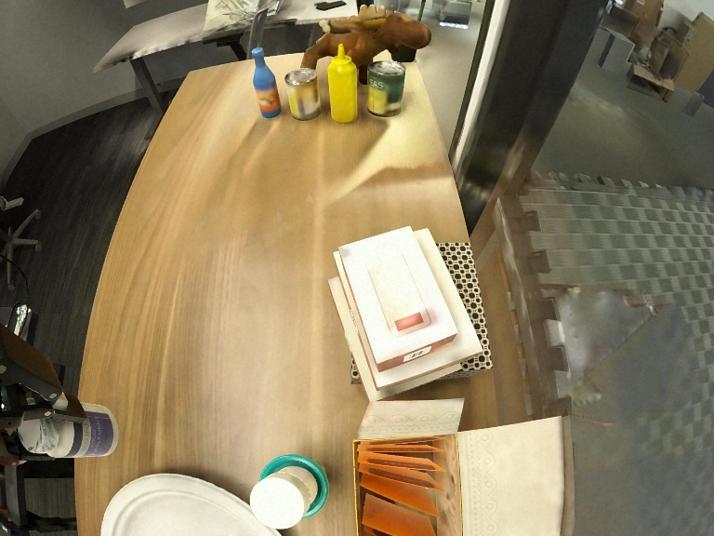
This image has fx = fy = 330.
Between the blue bottle @ [273, 103] and the small box @ [392, 307], the one closer to the camera is the small box.
Between the orange tea sachet @ [388, 518] and the brown toy @ [361, 45], the one closer to the camera is the orange tea sachet.
Between the point at [28, 319] and the white pill bottle @ [103, 438], the one closer to the camera is the white pill bottle @ [103, 438].
Between the point at [269, 214] and the small plain white bottle @ [306, 478], the one closer to the camera is the small plain white bottle @ [306, 478].
Between the point at [532, 89] and the point at [498, 454], the one closer to the camera is the point at [498, 454].
